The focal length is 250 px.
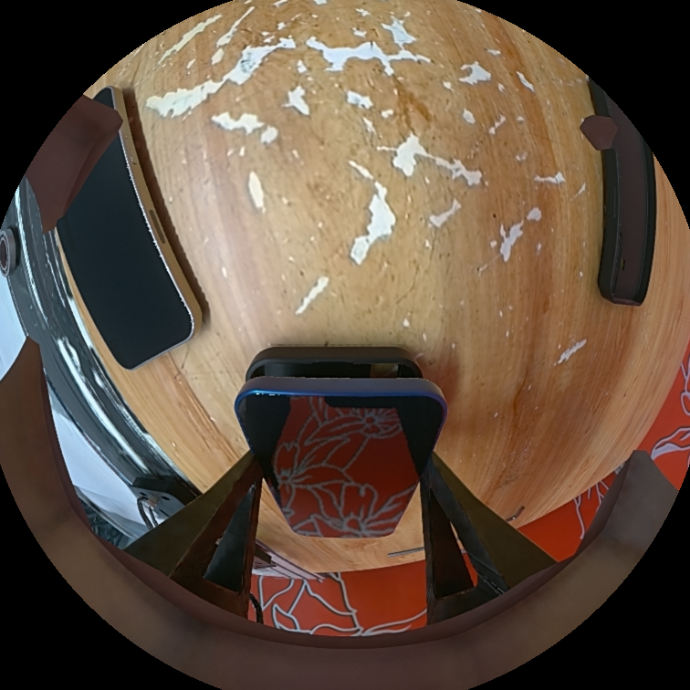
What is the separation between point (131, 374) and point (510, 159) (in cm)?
22.4

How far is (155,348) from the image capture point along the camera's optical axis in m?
0.10

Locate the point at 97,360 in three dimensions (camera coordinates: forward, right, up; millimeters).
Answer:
(111, -168, -10)

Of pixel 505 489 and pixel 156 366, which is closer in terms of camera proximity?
pixel 156 366

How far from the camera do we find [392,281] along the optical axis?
95mm

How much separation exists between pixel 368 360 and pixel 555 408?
6.16 inches

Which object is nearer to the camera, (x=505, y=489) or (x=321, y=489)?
(x=321, y=489)

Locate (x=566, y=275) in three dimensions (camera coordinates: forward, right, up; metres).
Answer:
(0.091, 0.115, 0.037)

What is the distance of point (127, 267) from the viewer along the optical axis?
3.01 inches

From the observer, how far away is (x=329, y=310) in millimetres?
100

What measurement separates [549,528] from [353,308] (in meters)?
0.60

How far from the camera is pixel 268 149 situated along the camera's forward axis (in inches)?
2.73

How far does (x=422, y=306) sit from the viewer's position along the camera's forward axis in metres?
0.10

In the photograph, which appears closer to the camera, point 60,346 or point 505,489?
point 60,346

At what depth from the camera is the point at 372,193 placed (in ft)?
0.26

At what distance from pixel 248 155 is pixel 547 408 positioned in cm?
22.2

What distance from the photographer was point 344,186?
0.08m

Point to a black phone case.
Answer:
[615,286]
